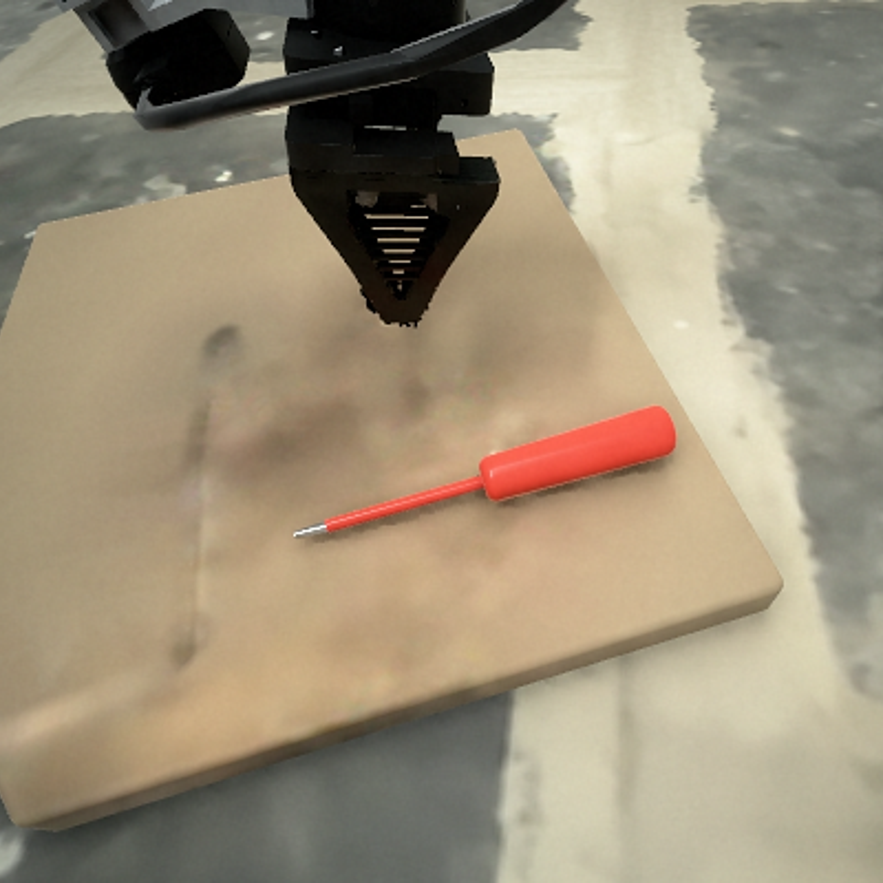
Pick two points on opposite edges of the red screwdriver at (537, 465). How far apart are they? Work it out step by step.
Actual size ~ 17.5 cm
Edge pixels: (293, 535), (675, 426)
Apparent size = sqrt((675 - 293)**2 + (535 - 426)**2) = 397 px
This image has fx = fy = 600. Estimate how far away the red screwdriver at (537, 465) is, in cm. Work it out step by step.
Depth = focal length * actual size / apparent size = 600 * 17.5 / 397 = 26.4 cm
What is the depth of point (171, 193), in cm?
50.3
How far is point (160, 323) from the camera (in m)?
0.367
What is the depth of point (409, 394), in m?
0.321
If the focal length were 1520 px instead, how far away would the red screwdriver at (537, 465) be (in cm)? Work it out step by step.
Depth = focal length * actual size / apparent size = 1520 * 17.5 / 397 = 67.0 cm
